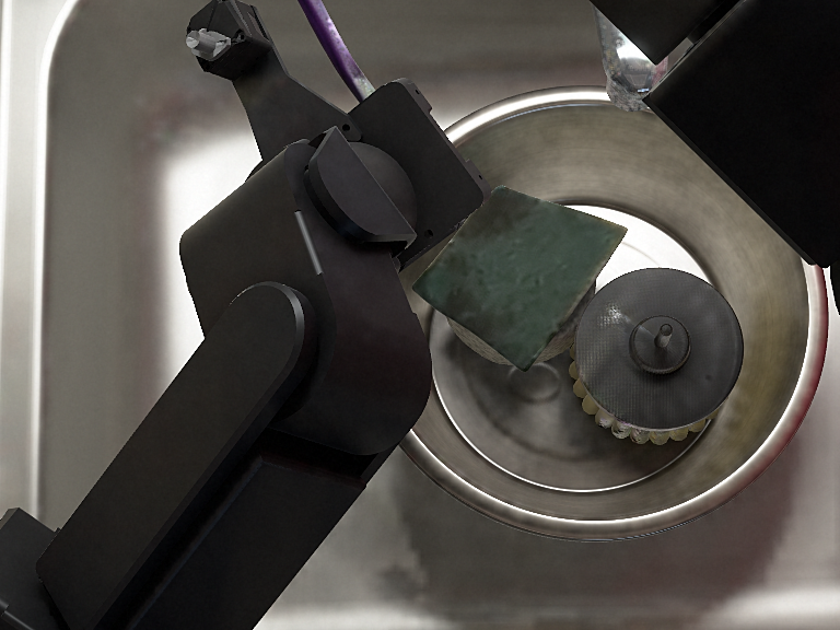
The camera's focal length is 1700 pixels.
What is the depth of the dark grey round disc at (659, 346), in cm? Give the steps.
Actual size ≈ 9.9 cm
Opposite edges: (615, 436), (695, 275)
Size in pixels = √((695 − 615)² + (436 − 275)²) = 180 px
Distance from the camera = focal length × actual size ÷ size in pixels = 1700 × 9.9 ÷ 180 = 93.5 cm
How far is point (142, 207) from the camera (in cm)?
99.0
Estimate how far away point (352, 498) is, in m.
0.642
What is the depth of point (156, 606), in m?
0.616
